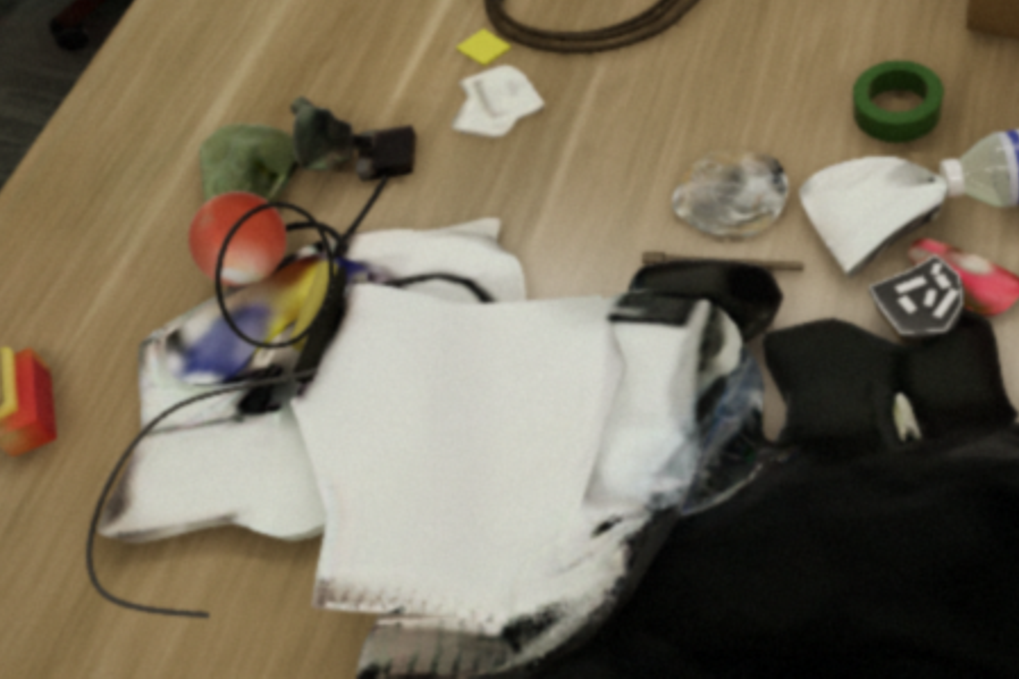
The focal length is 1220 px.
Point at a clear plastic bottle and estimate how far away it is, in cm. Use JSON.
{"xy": [995, 180], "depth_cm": 82.1}
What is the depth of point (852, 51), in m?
0.978
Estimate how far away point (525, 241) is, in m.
0.926
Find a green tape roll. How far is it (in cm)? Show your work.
Position in the image: (879, 121)
Edges: (853, 102), (941, 102)
Size in pixels = 941 - 853 = 88 px
Actual size ≈ 6.3 cm
Depth = focal length * actual size / size in pixels = 1220 * 6.3 / 88 = 87.3 cm
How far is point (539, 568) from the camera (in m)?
0.680
